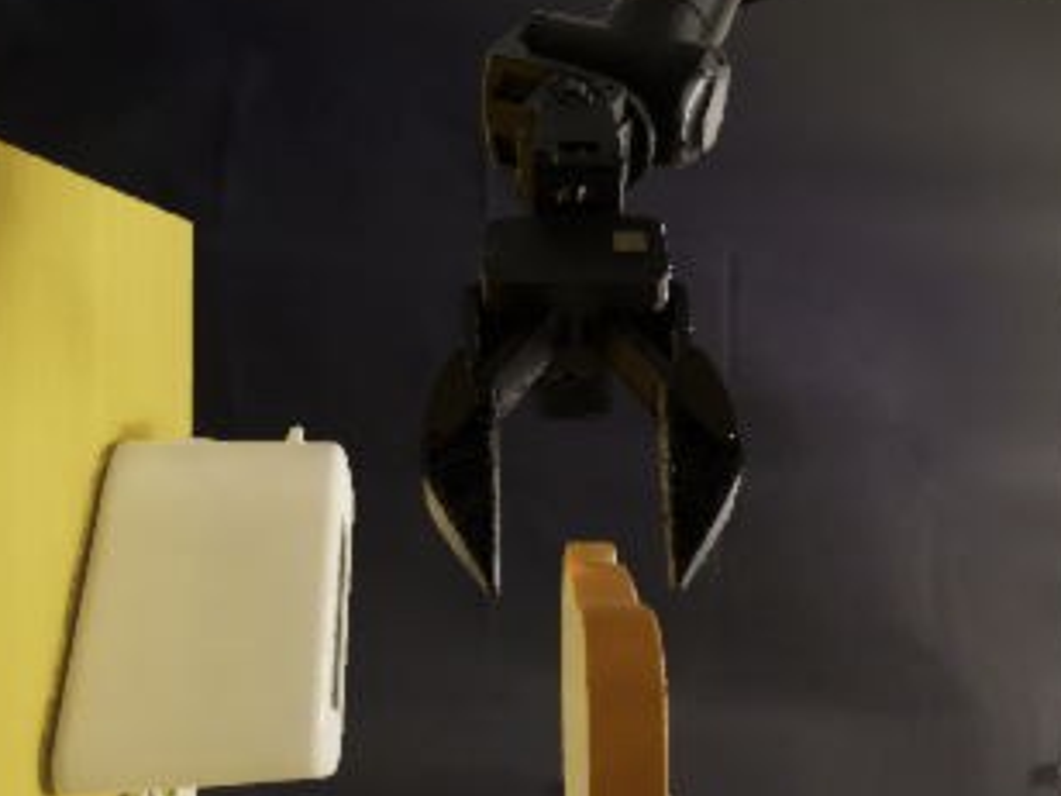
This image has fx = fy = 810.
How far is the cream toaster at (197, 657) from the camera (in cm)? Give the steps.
Physical size ≈ 21.8 cm
Opposite edges: (191, 788), (208, 441)
Size in the image = √((208 − 191)² + (788 − 441)²) = 347 px
Depth = focal length × physical size ÷ size in the image = 810 × 21.8 ÷ 347 = 50.9 cm
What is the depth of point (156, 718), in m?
0.489
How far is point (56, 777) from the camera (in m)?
0.473
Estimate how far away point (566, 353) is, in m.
0.357
